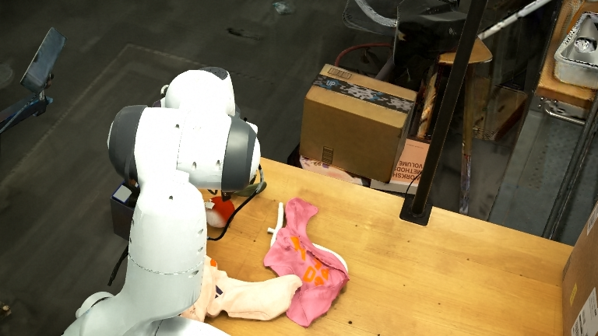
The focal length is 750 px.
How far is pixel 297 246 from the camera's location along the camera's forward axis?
5.878 feet

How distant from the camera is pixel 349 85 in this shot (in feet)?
8.156

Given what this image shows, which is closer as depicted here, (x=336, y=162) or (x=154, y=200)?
(x=154, y=200)

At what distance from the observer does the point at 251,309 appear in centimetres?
168.7

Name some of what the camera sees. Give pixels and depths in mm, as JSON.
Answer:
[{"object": "white branching tube", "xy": [281, 208], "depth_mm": 1936}, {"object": "closed cardboard box", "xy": [340, 133], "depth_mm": 2464}]

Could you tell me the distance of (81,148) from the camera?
10.948ft

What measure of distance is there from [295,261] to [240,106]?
6.459ft

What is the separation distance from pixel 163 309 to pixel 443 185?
2.454 m

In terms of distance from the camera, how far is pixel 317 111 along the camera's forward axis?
96.21 inches

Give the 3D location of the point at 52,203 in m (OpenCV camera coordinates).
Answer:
(-1.014, 0.146, 3.084)

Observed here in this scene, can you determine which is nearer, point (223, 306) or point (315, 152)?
point (223, 306)

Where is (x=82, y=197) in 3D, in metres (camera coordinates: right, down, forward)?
(-0.903, 0.122, 3.124)

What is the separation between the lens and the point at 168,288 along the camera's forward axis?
104.6cm

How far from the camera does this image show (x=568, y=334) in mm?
1669

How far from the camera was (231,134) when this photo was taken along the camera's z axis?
1046 millimetres

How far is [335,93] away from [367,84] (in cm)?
12.8

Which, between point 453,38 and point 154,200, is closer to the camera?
point 154,200

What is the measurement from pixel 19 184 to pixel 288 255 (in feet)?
5.814
